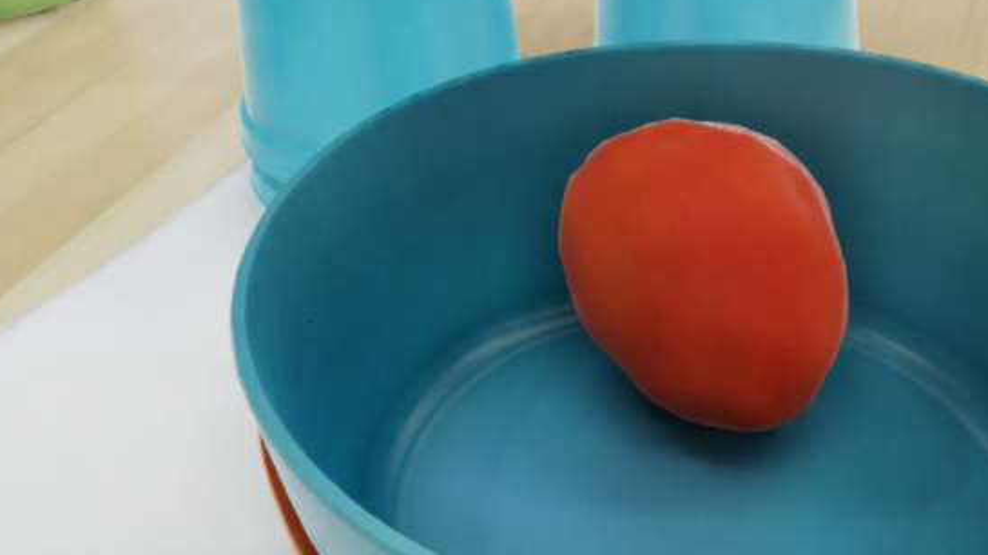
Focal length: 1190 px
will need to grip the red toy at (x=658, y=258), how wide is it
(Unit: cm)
3.9
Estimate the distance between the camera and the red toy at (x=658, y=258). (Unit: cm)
16.3
